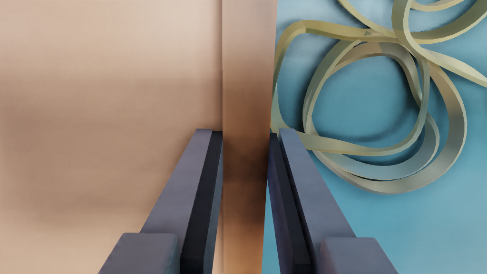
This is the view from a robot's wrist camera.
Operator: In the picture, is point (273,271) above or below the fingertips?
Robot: Below
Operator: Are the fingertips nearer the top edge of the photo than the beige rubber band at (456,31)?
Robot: No
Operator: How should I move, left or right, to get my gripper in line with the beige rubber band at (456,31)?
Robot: Right
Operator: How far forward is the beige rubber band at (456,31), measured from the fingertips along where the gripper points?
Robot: 6.1 centimetres
